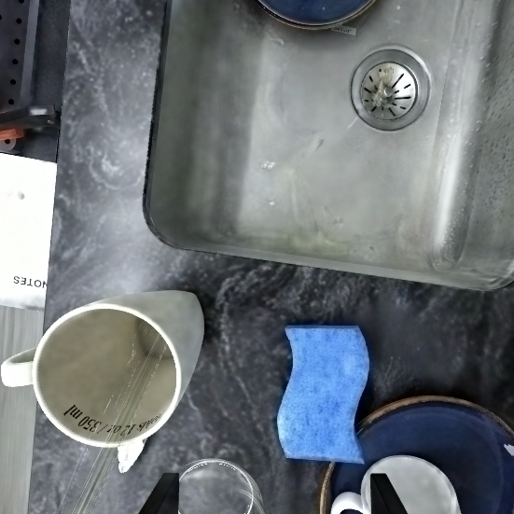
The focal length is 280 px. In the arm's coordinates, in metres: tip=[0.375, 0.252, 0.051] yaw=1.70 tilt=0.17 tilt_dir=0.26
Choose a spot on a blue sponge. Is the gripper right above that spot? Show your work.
Blue sponge: pixel (335, 381)
Going straight down, the gripper lands at: (275, 353)
Gap right in the picture ≈ 0.053 m
Gap up in the picture ≈ -0.011 m
Picture right, in the arm's axes = (cos(yaw), sin(yaw)) = (cos(1.70), sin(1.70)) = (-0.129, 0.992)
Picture up, in the arm's axes = (-sin(yaw), cos(yaw)) = (-0.992, -0.129)
Move = gap right * picture right + gap up * picture up = 0.053 * (-0.129, 0.992) + (-0.011) * (-0.992, -0.129) = (0.004, 0.054) m
Goal = tip + move = (0.375, 0.252) + (0.004, 0.054) = (0.379, 0.306) m
Length of the move = sqrt(0.004^2 + 0.054^2) = 0.054 m
Lined up (within 0.02 m)? 0.054 >= 0.02, so no
